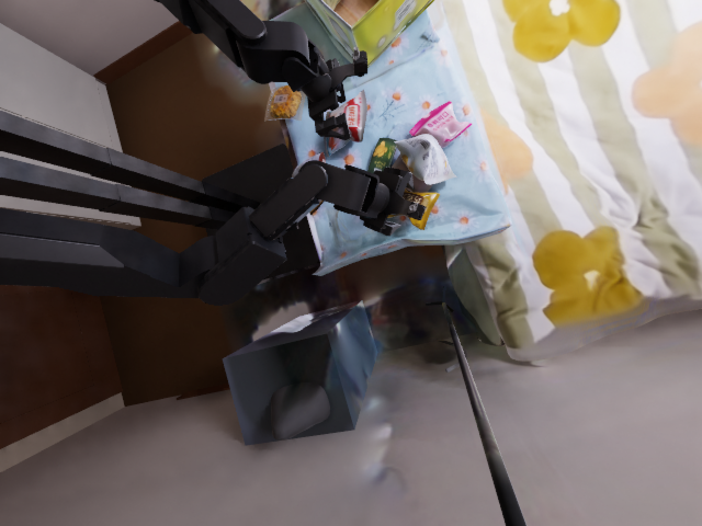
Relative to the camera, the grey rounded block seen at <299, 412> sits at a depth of 27.3 inches.
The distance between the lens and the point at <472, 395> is 16.4 inches.
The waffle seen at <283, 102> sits 24.7 inches from the camera.
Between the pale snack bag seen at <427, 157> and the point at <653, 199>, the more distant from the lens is the point at <653, 199>.
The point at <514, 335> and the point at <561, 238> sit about 10.9 inches from each other.
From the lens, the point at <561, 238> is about 24.9 inches away.
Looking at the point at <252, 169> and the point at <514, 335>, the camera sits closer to the point at <514, 335>.
